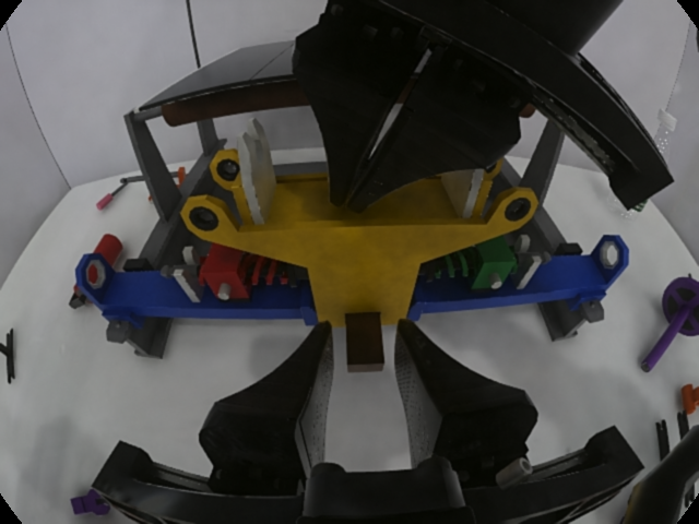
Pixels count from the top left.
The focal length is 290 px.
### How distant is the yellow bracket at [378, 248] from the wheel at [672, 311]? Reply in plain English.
About 36.0 cm, straight-line.

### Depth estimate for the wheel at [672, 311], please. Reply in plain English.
Depth: 17.2 cm.

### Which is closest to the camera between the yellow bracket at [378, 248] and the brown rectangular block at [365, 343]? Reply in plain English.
The yellow bracket is the nearer one.

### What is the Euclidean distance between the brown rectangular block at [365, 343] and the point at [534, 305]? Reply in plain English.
Estimated: 17.1 cm.

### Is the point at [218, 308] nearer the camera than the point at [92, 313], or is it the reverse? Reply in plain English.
The point at [218, 308] sits closer.

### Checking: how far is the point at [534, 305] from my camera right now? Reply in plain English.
About 21.4 cm.

